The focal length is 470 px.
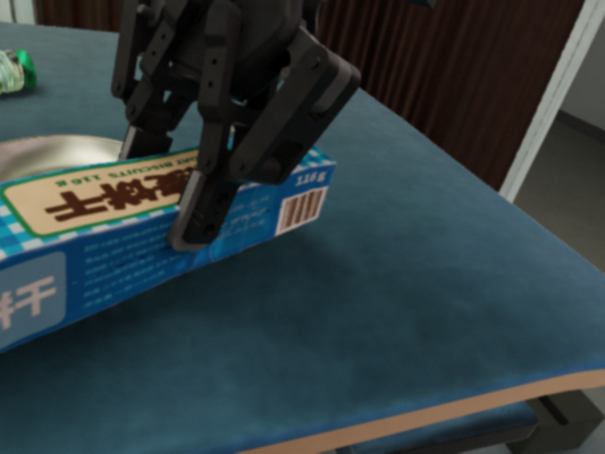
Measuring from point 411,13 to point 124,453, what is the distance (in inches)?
38.55

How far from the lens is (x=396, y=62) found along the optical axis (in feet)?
3.306

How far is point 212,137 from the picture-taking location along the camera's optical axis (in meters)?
0.193

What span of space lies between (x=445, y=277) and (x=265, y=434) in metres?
0.173

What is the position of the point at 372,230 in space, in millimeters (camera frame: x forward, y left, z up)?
(351, -52, -3)

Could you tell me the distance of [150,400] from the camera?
198mm

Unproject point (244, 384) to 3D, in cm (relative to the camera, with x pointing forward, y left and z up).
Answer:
(21.4, 2.7, -7.2)

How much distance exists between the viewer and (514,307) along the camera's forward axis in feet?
1.003

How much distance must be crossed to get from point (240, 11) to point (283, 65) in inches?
1.04

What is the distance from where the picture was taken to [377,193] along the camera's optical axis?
1.329 feet

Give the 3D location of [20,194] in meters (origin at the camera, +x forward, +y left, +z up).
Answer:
(0.183, 0.113, 0.013)

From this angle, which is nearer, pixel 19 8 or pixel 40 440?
pixel 40 440

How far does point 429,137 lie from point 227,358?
0.960m

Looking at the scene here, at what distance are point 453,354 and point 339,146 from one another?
0.885ft

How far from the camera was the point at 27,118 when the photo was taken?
40.0 cm

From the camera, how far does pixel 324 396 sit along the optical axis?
0.714 ft

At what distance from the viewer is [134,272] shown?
20.8cm

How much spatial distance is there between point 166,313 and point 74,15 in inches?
27.45

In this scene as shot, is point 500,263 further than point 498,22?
No

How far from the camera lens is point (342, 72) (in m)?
0.171

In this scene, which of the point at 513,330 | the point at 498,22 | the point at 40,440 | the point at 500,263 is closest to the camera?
the point at 40,440

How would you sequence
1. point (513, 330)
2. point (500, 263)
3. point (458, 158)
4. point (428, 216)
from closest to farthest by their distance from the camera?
point (513, 330) → point (500, 263) → point (428, 216) → point (458, 158)

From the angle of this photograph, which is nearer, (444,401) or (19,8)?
(444,401)
